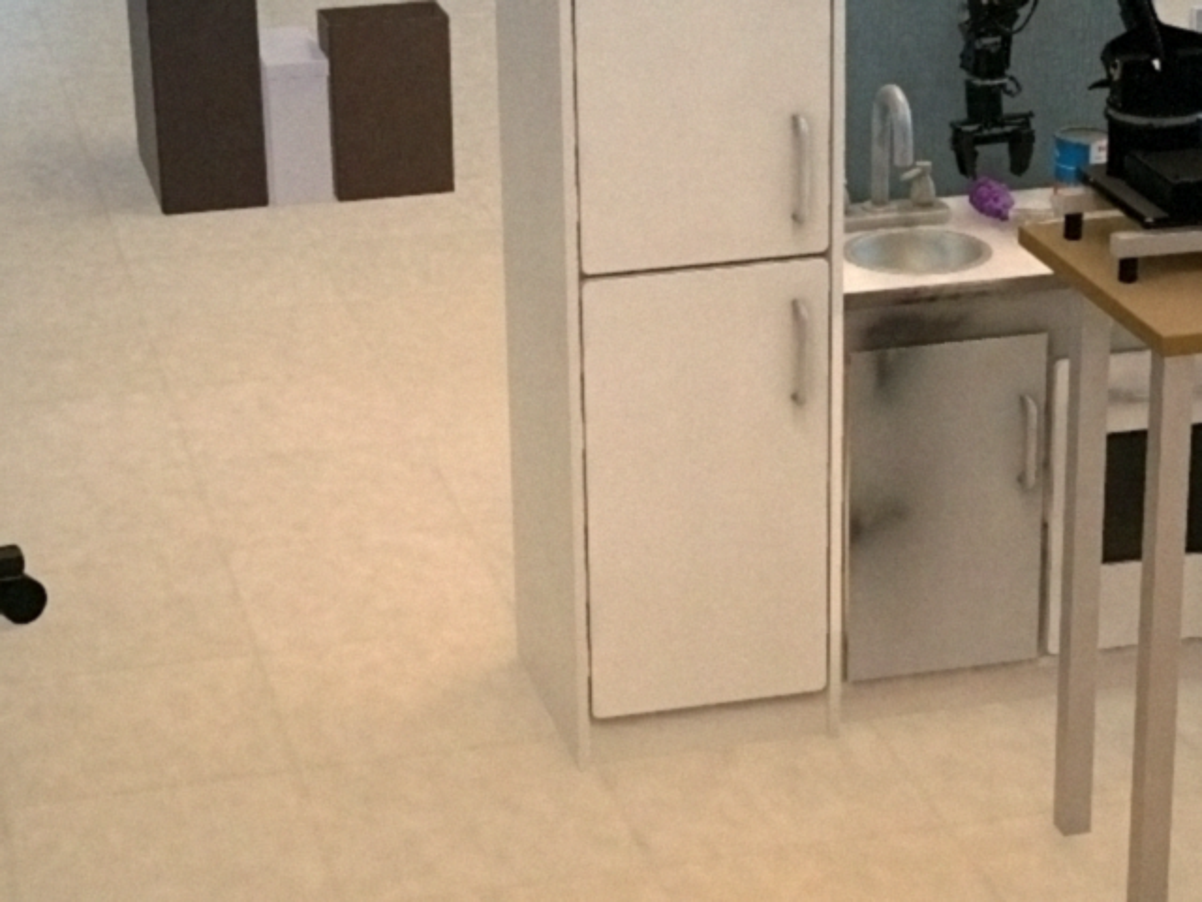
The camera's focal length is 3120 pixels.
The real-world width of the cupboard door at (x=940, y=476) is close to 0.22 m.
To fit around the fridge door at (x=722, y=525), the fingers should spread 0.26 m.
The camera is separated from the sink bowl at (x=949, y=252) by 3.38 m.
